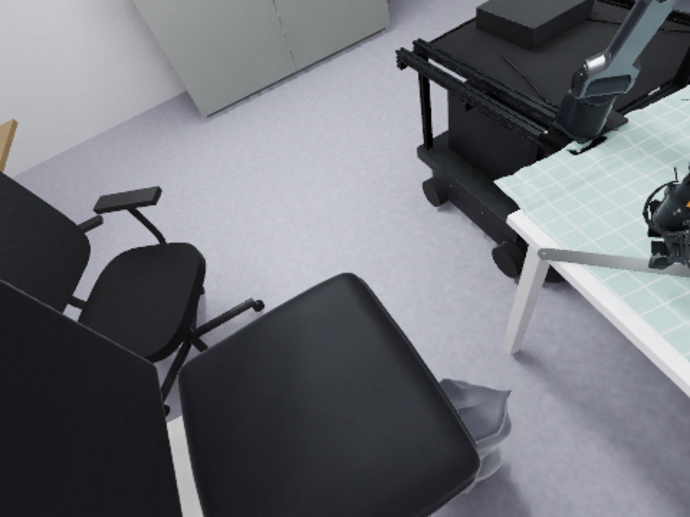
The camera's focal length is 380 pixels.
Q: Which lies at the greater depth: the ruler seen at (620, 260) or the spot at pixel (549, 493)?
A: The spot at pixel (549, 493)
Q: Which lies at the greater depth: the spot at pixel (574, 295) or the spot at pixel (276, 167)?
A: The spot at pixel (276, 167)
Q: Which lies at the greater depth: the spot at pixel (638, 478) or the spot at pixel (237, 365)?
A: The spot at pixel (638, 478)
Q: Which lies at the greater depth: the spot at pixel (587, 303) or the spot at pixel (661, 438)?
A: The spot at pixel (587, 303)
